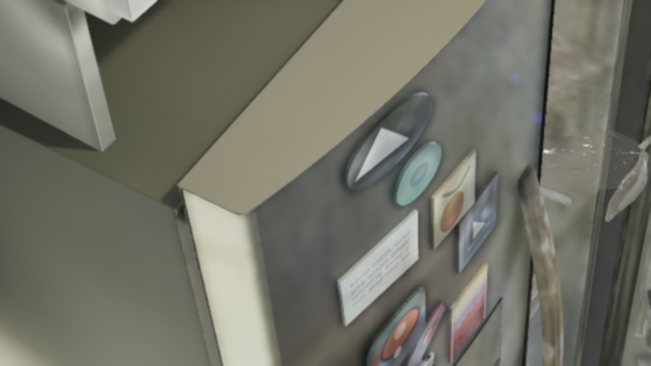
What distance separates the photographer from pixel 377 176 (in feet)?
3.30

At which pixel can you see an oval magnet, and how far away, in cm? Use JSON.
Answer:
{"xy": [404, 330], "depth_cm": 119.0}

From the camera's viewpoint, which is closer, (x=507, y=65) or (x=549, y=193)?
(x=507, y=65)

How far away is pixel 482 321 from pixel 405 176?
0.38m

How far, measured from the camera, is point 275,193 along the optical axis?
91.8 cm

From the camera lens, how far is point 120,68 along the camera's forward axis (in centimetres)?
107.2

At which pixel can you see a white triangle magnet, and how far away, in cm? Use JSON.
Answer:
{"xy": [391, 139], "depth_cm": 99.2}

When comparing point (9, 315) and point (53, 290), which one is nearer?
point (53, 290)

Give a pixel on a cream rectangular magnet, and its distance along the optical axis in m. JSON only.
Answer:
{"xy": [461, 179], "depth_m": 1.136}

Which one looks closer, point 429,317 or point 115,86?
point 115,86

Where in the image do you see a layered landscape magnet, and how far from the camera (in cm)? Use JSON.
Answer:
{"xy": [460, 313], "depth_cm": 128.9}

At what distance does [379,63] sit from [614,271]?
1.36m

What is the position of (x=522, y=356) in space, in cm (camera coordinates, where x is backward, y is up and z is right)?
(-161.5, -20.8, 23.6)

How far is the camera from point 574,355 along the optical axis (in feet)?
7.97

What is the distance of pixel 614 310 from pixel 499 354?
79.7 centimetres

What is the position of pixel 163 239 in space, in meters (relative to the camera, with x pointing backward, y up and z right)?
(-1.019, -0.043, -0.123)

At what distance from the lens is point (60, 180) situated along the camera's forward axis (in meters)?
1.05

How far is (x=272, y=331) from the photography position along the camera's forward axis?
1018 mm

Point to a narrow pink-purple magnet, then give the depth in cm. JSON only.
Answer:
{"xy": [417, 358], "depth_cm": 124.9}

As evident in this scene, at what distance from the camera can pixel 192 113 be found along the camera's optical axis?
1035mm

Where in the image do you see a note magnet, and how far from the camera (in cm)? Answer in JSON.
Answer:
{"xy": [396, 253], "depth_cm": 109.8}

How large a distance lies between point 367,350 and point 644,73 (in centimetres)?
102.9

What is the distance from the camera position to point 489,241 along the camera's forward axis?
1287mm
